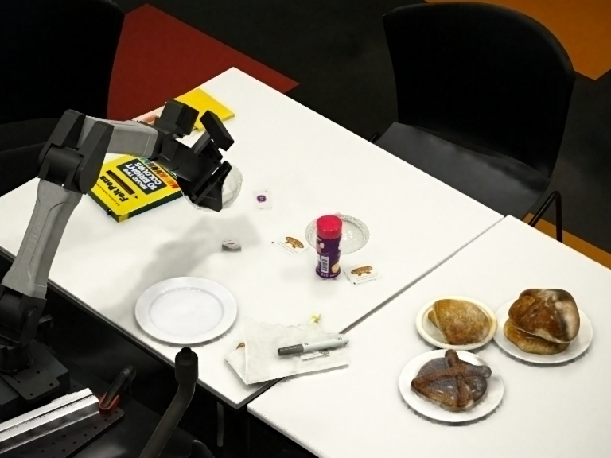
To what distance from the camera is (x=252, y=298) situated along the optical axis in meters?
3.85

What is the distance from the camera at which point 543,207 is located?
454.7 cm

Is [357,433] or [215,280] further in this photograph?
[215,280]

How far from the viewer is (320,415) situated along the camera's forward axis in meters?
3.61

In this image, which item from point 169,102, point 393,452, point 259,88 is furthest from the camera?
point 259,88

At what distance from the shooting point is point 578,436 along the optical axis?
3577 millimetres

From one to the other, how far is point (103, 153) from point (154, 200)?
0.53m

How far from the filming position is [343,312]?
3.83 meters

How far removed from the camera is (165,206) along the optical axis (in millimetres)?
4074

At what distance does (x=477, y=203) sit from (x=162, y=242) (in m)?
0.63

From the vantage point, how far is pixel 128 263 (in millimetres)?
3931

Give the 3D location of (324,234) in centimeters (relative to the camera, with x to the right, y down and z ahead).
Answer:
(3.6, 1.1, 383.3)

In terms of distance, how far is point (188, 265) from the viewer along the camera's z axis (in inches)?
154.73

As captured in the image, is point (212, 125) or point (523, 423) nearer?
point (523, 423)

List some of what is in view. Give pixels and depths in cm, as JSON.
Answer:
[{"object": "purple bottle", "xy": [326, 251], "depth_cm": 385.6}, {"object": "golden bread roll", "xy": [463, 315], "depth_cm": 372.1}, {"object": "white plate", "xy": [196, 322], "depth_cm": 379.6}, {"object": "white paper napkin", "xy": [266, 366], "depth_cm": 367.4}, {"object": "large brown bread", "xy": [542, 317], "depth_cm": 369.5}, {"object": "dark brown bread", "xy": [450, 386], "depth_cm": 362.5}]

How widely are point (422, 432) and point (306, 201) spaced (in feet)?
2.25

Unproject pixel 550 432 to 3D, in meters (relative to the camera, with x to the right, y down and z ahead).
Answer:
(0.426, 0.354, 3.584)

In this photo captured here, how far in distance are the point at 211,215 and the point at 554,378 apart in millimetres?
784
